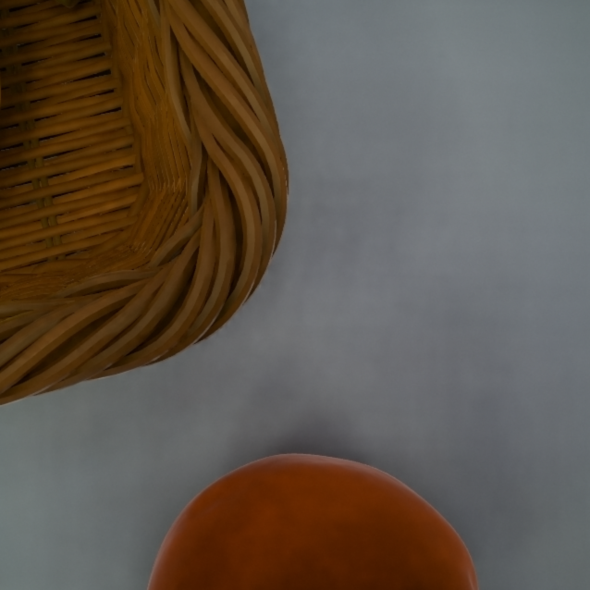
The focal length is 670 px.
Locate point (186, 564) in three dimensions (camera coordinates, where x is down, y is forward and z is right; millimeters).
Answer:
(53, 130, -21)

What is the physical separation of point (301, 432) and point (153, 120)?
0.090 m

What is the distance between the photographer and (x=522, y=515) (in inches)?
7.10

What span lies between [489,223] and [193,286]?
108mm

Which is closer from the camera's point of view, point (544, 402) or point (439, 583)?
point (439, 583)

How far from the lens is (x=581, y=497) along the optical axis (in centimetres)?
18.1

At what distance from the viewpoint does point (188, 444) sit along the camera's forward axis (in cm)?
18.2

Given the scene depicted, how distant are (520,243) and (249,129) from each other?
10.3cm

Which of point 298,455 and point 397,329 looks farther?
point 397,329

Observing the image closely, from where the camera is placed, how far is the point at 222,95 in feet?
0.387

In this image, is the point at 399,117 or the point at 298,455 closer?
the point at 298,455

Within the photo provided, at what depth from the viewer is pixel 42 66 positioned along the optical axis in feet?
0.625

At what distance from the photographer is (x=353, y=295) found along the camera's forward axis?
18.8 cm

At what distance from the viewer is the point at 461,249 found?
0.190m

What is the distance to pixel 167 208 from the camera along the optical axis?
14.3 cm

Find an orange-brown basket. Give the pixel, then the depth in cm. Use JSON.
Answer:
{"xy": [61, 313], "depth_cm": 11.4}

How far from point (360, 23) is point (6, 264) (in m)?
0.123

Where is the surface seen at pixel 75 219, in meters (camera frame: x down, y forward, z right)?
(-0.021, 0.185, -0.061)
